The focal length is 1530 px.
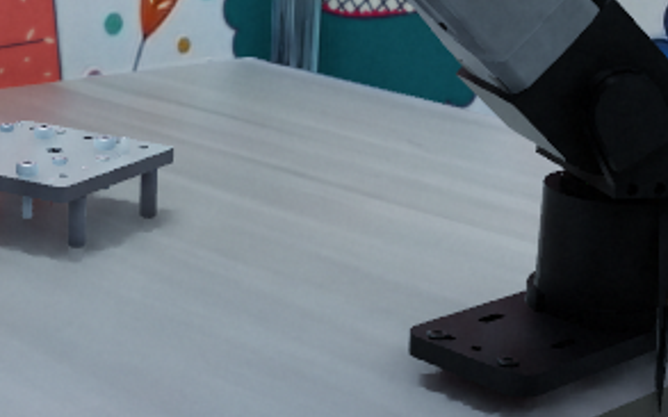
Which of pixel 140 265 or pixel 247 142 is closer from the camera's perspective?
pixel 140 265

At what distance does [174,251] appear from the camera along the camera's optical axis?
83.9cm

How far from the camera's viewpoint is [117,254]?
83.0cm

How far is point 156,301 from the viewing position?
0.760 m

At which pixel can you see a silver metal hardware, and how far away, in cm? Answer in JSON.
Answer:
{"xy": [69, 172], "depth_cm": 83.9}

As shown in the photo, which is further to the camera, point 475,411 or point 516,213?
point 516,213

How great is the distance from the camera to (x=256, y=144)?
3.560 ft

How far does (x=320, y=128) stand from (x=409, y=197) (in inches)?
7.43

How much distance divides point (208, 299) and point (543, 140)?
0.658 feet

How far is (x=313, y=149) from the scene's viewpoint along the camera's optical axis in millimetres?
1080

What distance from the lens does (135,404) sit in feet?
2.095

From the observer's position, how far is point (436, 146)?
1.105 meters

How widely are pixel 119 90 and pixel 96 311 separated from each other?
1.720 ft

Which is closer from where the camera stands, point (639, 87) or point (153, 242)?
point (639, 87)

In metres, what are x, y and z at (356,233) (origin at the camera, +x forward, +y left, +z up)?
(0.889, -0.013, -0.014)

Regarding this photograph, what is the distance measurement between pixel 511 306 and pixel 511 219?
223mm

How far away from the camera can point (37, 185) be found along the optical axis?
2.677 feet

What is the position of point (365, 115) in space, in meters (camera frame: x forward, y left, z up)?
(1.196, -0.025, 0.073)
